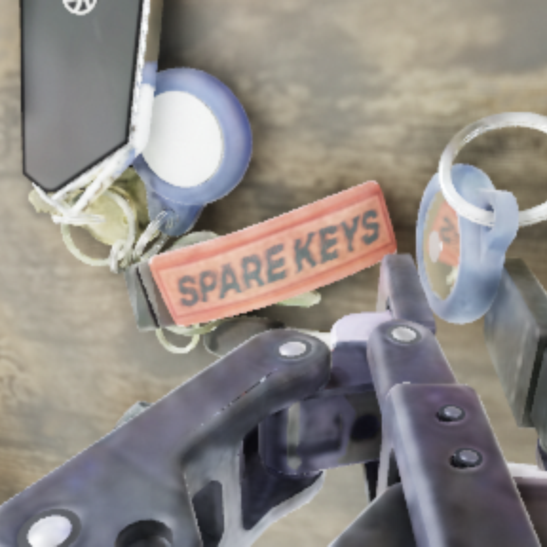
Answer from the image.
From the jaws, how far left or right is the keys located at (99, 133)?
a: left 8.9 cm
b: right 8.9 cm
a
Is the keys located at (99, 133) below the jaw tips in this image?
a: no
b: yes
a
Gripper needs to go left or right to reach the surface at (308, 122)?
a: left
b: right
a
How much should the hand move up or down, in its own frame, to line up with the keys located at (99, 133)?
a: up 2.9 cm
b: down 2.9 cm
a
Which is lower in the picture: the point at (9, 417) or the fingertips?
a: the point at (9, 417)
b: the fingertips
a
